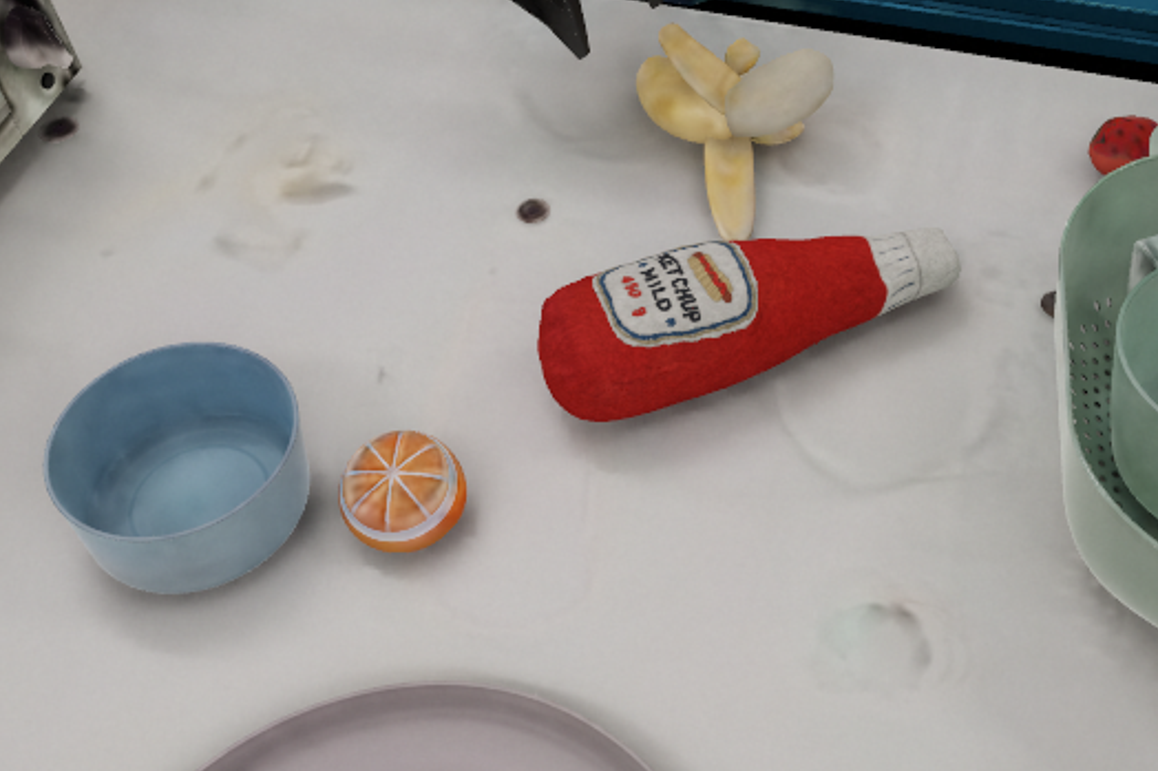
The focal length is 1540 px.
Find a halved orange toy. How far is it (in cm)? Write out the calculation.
Location: (409, 480)
Opposite edges: (338, 491), (466, 491)
Span in pixels = 466 - 338 = 128 px
Actual span ~ 5.9 cm
Distance = focal length * actual span / span in pixels = 1540 * 5.9 / 128 = 71.0 cm
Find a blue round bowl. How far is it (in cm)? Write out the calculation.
Location: (188, 445)
Opposite edges: (114, 365), (260, 564)
Span in pixels = sqrt((260 - 114)**2 + (564 - 365)**2) = 247 px
Actual span ~ 12.1 cm
Distance = focal length * actual span / span in pixels = 1540 * 12.1 / 247 = 75.4 cm
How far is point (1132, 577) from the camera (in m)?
0.653
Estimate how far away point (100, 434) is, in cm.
74.2
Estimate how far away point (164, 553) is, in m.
0.679
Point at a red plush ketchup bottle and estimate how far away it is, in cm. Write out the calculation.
Location: (761, 303)
Opposite edges: (541, 368), (947, 238)
Span in pixels = sqrt((947 - 541)**2 + (368 - 238)**2) = 426 px
Actual span ~ 22.9 cm
Distance = focal length * actual span / span in pixels = 1540 * 22.9 / 426 = 82.8 cm
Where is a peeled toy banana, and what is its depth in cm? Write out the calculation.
Location: (759, 98)
Opposite edges: (638, 71), (771, 145)
Span in pixels = sqrt((771 - 638)**2 + (145 - 71)**2) = 152 px
Actual span ~ 9.3 cm
Distance = focal length * actual span / span in pixels = 1540 * 9.3 / 152 = 94.2 cm
